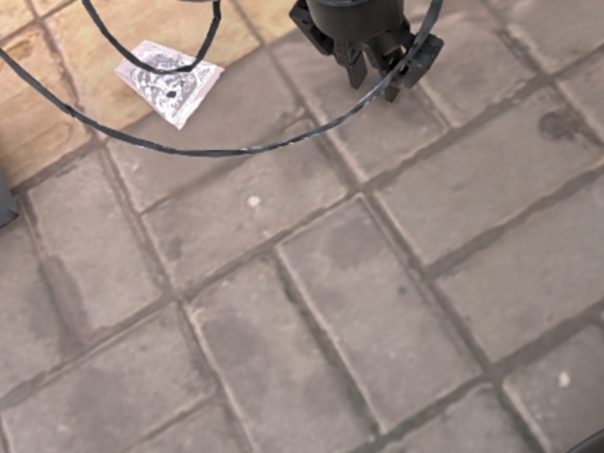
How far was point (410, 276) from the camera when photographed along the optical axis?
58.2 centimetres

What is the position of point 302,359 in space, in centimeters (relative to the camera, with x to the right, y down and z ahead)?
(0.1, 11.5, 58.0)

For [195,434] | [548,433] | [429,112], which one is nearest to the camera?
[548,433]

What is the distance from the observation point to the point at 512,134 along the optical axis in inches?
23.76

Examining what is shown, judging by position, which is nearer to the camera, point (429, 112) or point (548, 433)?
point (548, 433)

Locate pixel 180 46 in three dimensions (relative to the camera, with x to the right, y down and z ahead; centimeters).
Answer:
(-13.2, -19.5, 72.5)

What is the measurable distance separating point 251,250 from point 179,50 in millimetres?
250

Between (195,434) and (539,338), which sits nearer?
(539,338)

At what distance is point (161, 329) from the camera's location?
62.1cm

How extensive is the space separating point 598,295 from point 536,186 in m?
0.11

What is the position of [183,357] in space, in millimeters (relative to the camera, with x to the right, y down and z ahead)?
(-106, 117, 607)

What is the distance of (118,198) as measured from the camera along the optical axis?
67.8 cm

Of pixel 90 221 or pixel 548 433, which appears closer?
pixel 548 433

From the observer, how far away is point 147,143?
455 millimetres

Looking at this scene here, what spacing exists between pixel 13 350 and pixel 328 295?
308mm

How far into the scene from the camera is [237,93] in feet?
2.26

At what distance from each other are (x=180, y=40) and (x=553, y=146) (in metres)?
0.40

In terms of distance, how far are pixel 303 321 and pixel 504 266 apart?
0.18 m

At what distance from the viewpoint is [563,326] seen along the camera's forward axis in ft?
1.77

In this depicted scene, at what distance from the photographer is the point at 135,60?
1.440 ft

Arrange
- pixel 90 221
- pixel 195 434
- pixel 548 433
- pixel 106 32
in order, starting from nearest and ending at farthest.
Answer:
pixel 106 32, pixel 548 433, pixel 195 434, pixel 90 221

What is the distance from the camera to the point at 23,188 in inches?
27.94

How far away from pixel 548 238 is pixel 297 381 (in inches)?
9.71
